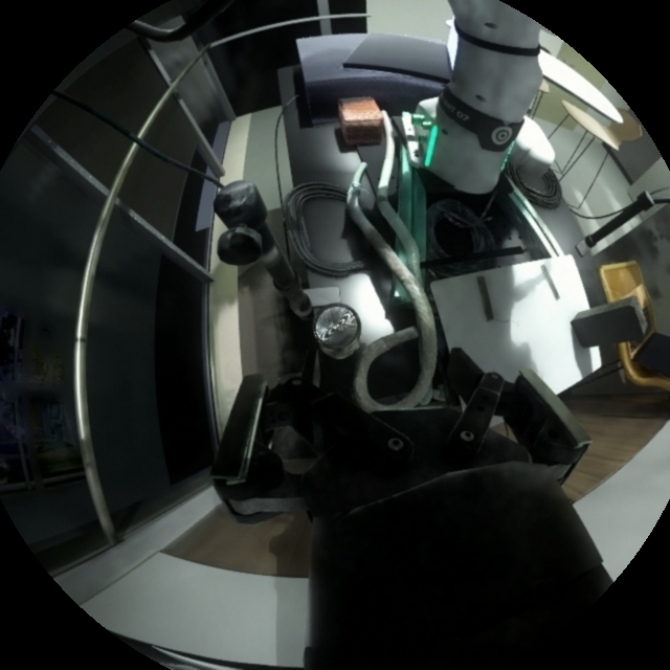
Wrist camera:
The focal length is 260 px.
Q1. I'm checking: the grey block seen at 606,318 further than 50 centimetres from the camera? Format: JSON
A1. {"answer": false}

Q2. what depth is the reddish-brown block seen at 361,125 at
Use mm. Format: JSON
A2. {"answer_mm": 358}

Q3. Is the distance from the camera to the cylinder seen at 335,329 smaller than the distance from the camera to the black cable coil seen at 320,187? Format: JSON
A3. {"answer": true}

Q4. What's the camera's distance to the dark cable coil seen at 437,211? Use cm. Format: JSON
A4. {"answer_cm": 34.9}

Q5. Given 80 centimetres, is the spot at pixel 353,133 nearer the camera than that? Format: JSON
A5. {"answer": true}

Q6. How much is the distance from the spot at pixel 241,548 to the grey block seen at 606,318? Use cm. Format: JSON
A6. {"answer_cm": 79.8}

